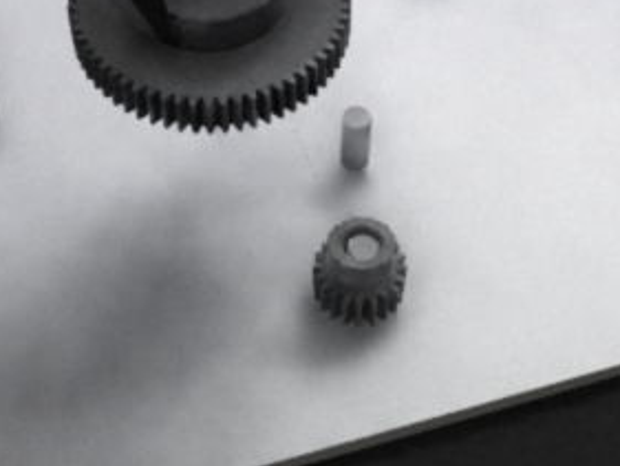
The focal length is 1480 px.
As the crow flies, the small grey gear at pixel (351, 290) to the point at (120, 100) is 70 millimeters.
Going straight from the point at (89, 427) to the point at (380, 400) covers 67 millimeters.
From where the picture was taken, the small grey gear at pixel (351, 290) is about 351 millimeters away.
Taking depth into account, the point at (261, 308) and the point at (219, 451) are 39 millimeters apart.
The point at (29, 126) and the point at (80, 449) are 94 millimeters apart.
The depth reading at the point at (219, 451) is 341 millimeters.
